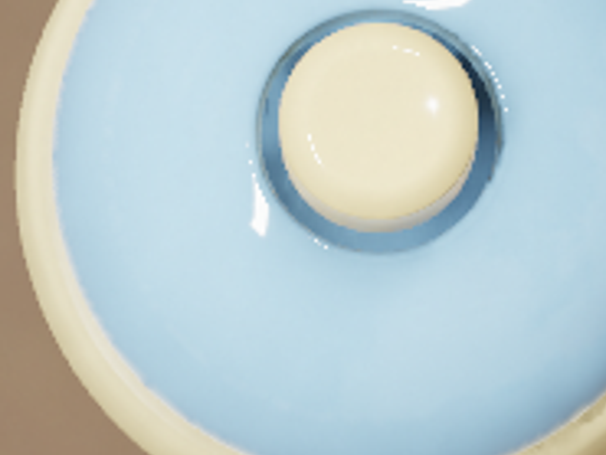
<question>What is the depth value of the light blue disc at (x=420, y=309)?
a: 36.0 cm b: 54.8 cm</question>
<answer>b: 54.8 cm</answer>
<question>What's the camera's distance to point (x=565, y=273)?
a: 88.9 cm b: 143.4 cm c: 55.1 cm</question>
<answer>c: 55.1 cm</answer>
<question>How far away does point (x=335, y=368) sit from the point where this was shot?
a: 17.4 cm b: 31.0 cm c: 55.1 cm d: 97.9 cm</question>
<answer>c: 55.1 cm</answer>
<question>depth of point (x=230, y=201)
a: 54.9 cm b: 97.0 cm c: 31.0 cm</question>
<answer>a: 54.9 cm</answer>
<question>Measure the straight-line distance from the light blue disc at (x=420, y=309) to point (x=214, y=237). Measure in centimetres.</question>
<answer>1.9 cm</answer>
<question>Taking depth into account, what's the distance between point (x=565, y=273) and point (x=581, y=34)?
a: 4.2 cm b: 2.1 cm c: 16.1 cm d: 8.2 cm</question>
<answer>b: 2.1 cm</answer>
